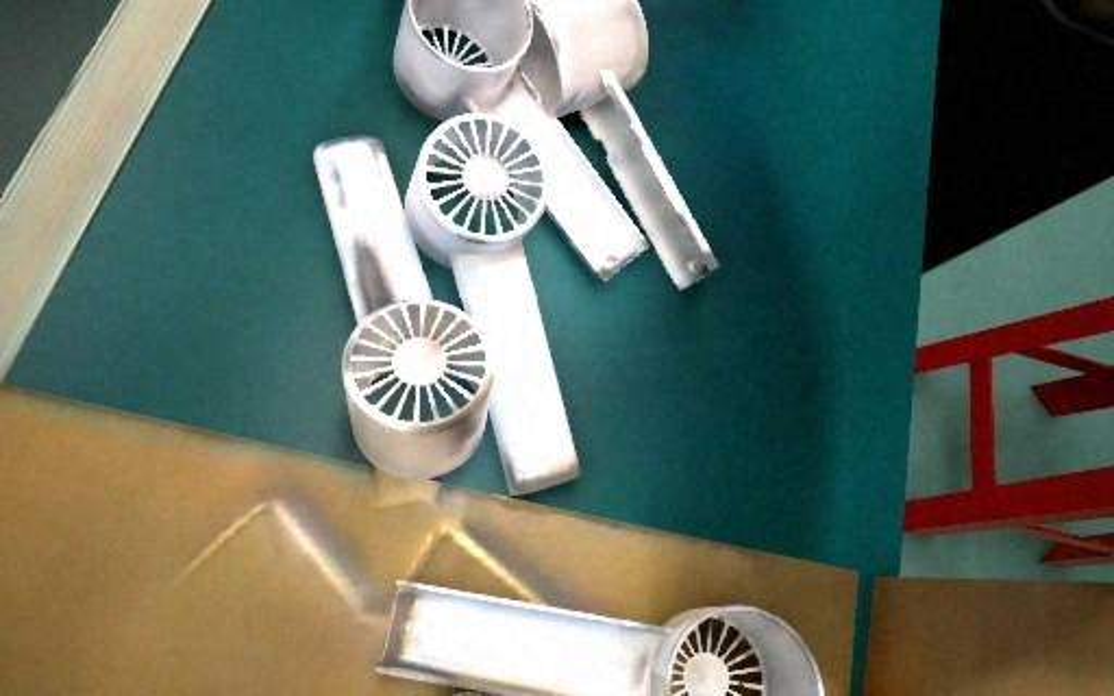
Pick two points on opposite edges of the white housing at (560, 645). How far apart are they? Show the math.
Real size ≈ 16.4 cm
Endpoints: (385, 633), (815, 664)
Size in pixels = √((815 - 385)² + (664 - 633)²) = 431 px
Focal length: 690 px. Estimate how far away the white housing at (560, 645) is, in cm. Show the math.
Distance = focal length × real size / size in pixels = 690 × 16.4 / 431 = 26.3 cm
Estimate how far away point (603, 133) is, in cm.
35.9
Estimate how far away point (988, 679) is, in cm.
25.2
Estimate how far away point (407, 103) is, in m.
0.349
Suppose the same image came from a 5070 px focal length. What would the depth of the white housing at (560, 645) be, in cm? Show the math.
Distance = focal length × real size / size in pixels = 5070 × 16.4 / 431 = 192.9 cm
